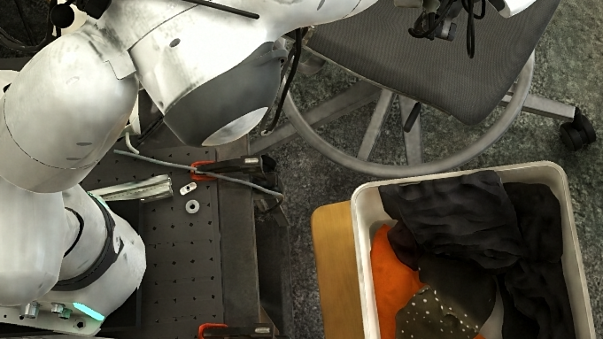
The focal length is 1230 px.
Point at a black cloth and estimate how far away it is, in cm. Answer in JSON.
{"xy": [478, 234], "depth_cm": 169.2}
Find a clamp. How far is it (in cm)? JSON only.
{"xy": [258, 176], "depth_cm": 171.8}
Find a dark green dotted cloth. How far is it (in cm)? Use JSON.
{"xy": [428, 304], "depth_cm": 165.5}
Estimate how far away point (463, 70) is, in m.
1.824
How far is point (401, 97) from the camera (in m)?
2.439
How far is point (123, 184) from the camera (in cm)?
167.6
